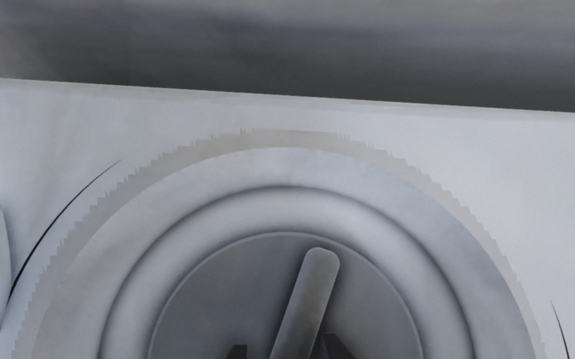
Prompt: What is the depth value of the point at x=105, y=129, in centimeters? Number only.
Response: 11.1

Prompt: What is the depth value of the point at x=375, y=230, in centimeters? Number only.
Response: 13.9

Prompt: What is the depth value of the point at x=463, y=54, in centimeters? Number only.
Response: 14.4

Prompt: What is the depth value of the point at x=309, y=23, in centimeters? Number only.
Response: 13.3

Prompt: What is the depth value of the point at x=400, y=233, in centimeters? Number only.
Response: 13.9

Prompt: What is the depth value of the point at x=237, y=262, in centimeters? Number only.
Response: 12.7

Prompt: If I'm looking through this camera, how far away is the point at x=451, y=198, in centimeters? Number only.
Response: 10.6

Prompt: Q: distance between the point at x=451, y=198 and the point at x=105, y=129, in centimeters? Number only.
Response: 7.4

